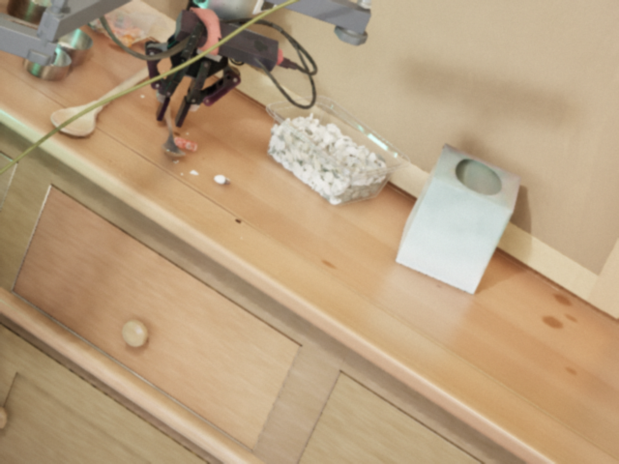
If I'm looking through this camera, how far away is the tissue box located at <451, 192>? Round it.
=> 2.8 metres
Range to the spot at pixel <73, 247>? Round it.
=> 2.9 metres
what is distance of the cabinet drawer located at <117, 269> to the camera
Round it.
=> 2.8 metres
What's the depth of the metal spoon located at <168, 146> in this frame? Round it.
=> 2.8 metres
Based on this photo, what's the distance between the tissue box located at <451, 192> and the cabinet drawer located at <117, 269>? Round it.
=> 0.4 metres
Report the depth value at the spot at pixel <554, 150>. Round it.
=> 2.9 metres
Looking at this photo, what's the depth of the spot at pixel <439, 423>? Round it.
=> 2.7 metres
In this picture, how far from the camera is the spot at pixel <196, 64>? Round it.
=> 2.8 metres
